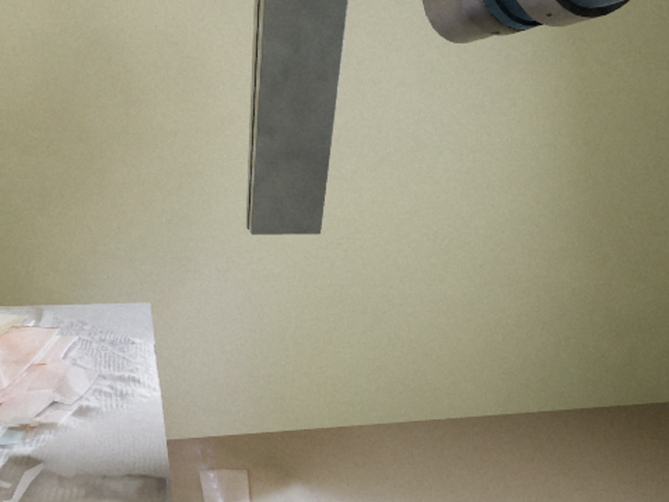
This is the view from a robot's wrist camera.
closer one? point x=389, y=257 / point x=163, y=168
Answer in a sentence. Pretty sure it's point x=163, y=168.
what depth is point x=227, y=340 at
Tell me briefly. Roughly 165 cm from the viewpoint.
What is the distance between the camera and point x=240, y=139? Tell me briefly. Around 154 cm.
Say whether point x=192, y=271 is located less than 200 cm from the camera that shot this. yes
